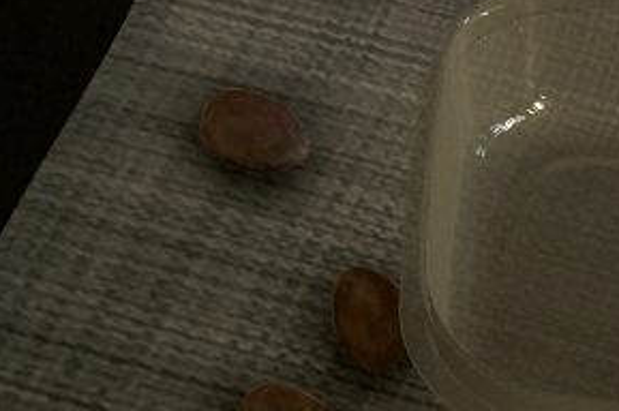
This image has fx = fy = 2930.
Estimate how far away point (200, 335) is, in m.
0.49
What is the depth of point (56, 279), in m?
0.50
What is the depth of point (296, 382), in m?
0.48
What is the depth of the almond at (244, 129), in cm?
52.3
